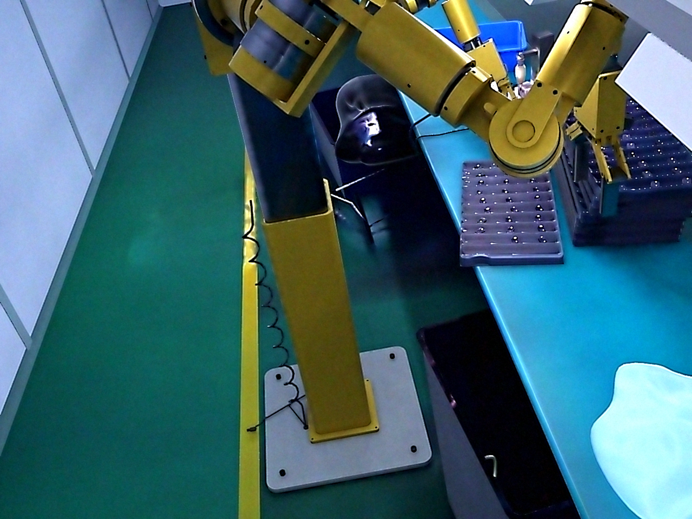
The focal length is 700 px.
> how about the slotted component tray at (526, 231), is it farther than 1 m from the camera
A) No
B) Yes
B
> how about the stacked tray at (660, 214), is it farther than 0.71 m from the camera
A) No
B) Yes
B
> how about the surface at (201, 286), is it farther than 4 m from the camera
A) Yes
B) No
B
